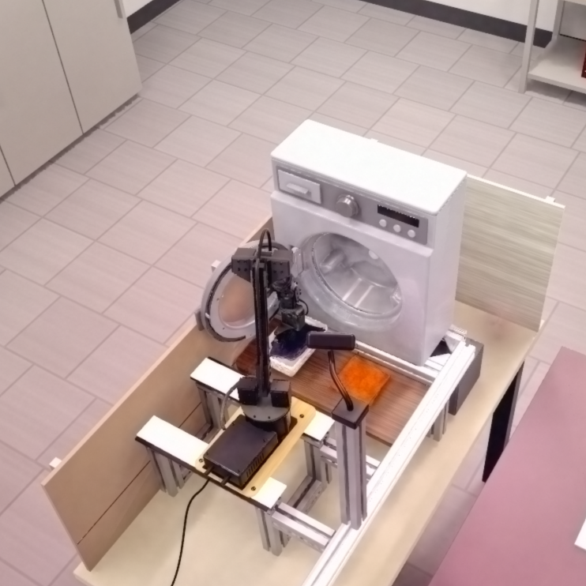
Question: Tell me how far into the scene the washing machine soap drawer at [298, 183] sits, measured from the camera.
Answer: 1.71 m

Question: Tell me how far into the scene pixel [138, 347] sits, measured from the camera.
Answer: 3.17 m

Question: Tell me how far into the scene pixel [46, 522] sits, measured from the camera.
Answer: 2.69 m

Question: Tell me how far into the scene pixel [516, 302] sits, measured from the camera.
Answer: 2.09 m

